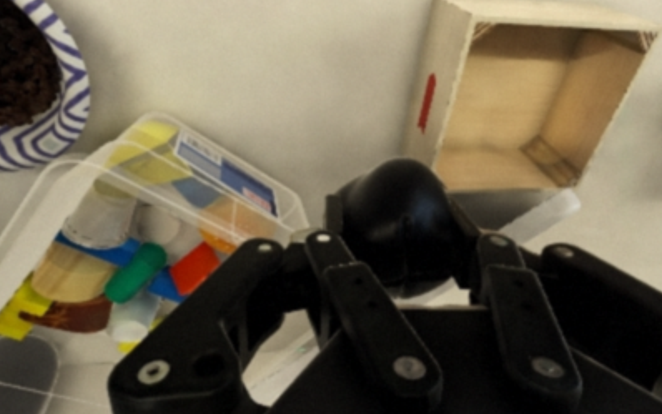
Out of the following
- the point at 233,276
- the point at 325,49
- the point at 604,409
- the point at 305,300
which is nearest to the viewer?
the point at 604,409

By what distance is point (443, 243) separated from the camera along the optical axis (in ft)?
0.49

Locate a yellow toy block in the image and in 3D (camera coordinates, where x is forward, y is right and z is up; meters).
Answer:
(24, 301), at (0.356, -0.276, -0.082)

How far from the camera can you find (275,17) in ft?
0.82

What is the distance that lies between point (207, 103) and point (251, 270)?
217 mm

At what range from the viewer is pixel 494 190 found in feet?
0.96

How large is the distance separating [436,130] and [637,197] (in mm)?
311

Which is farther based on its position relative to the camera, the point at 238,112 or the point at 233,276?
the point at 238,112

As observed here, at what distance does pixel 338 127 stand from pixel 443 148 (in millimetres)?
99

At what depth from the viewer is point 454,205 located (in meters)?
0.16

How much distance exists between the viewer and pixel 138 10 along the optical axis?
23.6cm

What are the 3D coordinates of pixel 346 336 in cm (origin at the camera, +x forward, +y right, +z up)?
(8.9, 0.4, -2.8)

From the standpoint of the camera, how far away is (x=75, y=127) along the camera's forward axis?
0.25 metres

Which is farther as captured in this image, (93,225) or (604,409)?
(93,225)

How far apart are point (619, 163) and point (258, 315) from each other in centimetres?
41.6

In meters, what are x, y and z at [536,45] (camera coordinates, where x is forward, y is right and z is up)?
(0.282, 0.162, 0.128)

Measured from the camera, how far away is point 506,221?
1.362 ft

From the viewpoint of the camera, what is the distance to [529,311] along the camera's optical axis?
0.09 meters
